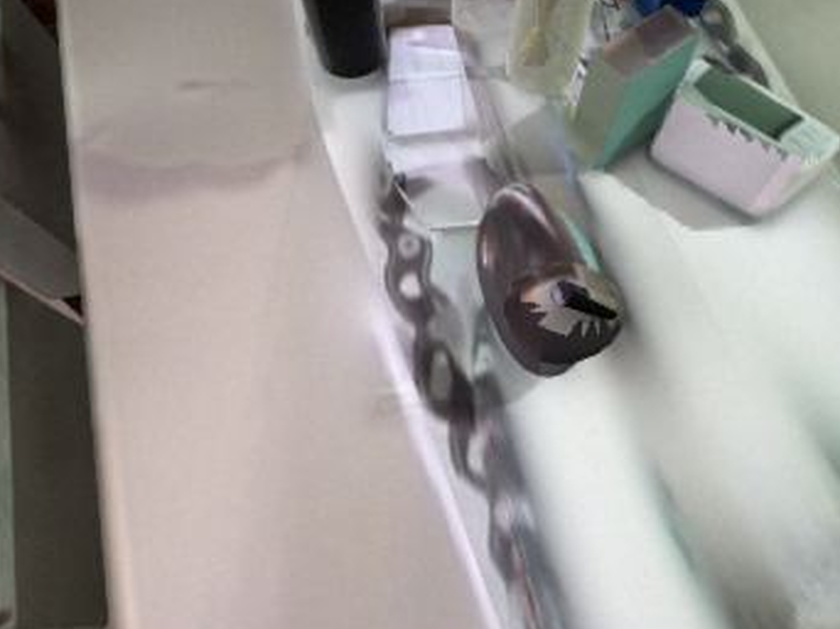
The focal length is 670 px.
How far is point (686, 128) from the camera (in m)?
0.581
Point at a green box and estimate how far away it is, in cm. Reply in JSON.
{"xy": [647, 65], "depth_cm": 53.5}
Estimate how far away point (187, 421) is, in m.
0.552
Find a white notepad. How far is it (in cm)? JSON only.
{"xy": [418, 97], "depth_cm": 66.4}
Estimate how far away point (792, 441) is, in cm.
53.0
